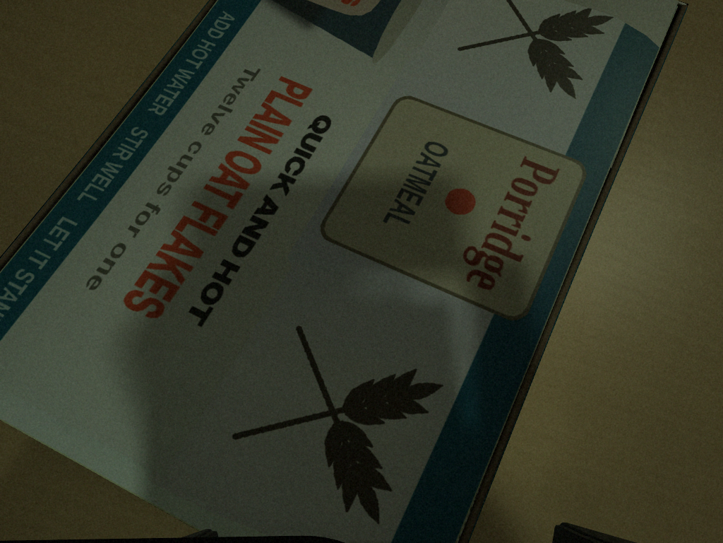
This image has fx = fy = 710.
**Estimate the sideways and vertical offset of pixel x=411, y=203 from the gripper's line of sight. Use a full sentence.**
To aim the arm at pixel x=411, y=203, jog it 1.4 centimetres right and 1.6 centimetres up.

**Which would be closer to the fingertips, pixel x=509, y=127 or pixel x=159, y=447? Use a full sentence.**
Of pixel x=509, y=127 and pixel x=159, y=447, the one closer to the gripper's fingertips is pixel x=159, y=447.

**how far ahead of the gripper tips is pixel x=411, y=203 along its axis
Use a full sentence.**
In the gripper's forward direction, the gap from the tips to pixel x=411, y=203 measures 14.9 centimetres.

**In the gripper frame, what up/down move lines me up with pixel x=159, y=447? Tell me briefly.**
Move the gripper 3.7 centimetres down.

